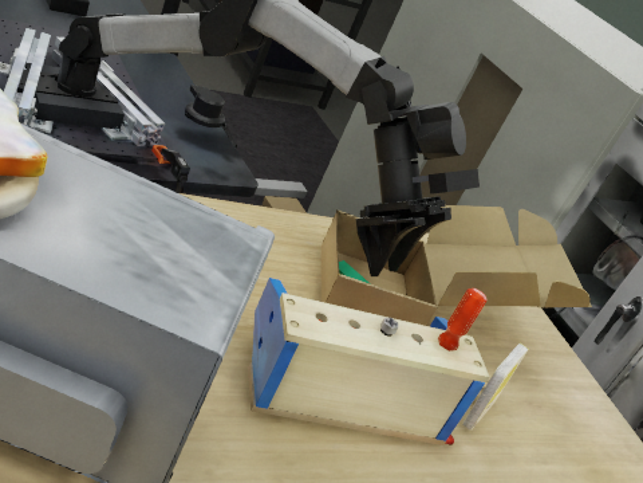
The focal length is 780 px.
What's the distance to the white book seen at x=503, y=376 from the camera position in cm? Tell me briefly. The depth is 95.1 centimeters.
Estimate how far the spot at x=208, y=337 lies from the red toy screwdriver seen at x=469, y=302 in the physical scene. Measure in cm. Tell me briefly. That's roughly 39.3 centimeters.
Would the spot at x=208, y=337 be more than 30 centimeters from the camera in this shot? Yep
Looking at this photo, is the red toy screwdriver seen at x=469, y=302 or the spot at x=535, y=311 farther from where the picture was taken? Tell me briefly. The spot at x=535, y=311 is more distant.
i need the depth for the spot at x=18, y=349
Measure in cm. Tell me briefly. I'd say 59.2 centimeters.
